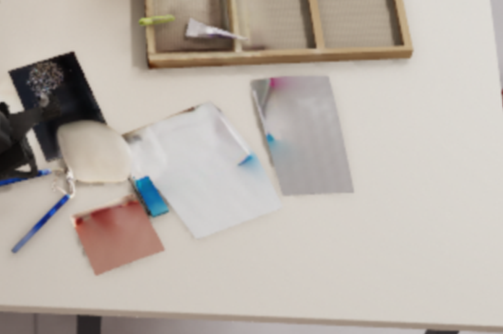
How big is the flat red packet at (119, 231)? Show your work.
Physical size ≈ 10.2 cm
Edges: (83, 245), (149, 221)
Size in the image = √((149 - 83)² + (245 - 221)²) = 70 px
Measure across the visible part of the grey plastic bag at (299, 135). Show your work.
Physical size ≈ 11.6 cm
Edges: (267, 143), (340, 127)
Size in the image = √((340 - 267)² + (143 - 127)²) = 75 px
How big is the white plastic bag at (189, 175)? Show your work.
Physical size ≈ 15.9 cm
Edges: (155, 189), (253, 151)
Size in the image = √((253 - 155)² + (189 - 151)²) = 105 px
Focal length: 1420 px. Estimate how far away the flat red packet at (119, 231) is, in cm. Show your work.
Depth = focal length · physical size / size in the image = 1420 · 10.2 / 70 = 206.9 cm
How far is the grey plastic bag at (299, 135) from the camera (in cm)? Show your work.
Depth = focal length · physical size / size in the image = 1420 · 11.6 / 75 = 219.6 cm
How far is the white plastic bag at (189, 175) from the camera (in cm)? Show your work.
Depth = focal length · physical size / size in the image = 1420 · 15.9 / 105 = 215.0 cm
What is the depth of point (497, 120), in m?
2.155
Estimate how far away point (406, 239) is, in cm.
202.7
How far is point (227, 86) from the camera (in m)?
2.157
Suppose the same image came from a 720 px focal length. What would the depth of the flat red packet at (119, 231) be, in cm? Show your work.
Depth = focal length · physical size / size in the image = 720 · 10.2 / 70 = 104.9 cm
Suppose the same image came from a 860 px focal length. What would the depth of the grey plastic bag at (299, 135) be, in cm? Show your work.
Depth = focal length · physical size / size in the image = 860 · 11.6 / 75 = 133.0 cm
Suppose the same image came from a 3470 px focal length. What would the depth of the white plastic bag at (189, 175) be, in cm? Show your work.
Depth = focal length · physical size / size in the image = 3470 · 15.9 / 105 = 525.5 cm
